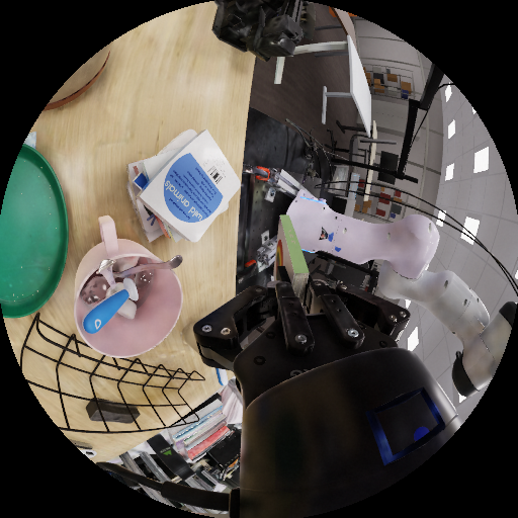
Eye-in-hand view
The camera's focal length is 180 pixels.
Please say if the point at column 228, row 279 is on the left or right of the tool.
left

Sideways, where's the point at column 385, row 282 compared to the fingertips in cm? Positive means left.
-29.4

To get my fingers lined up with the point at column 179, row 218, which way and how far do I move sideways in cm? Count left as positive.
11.4

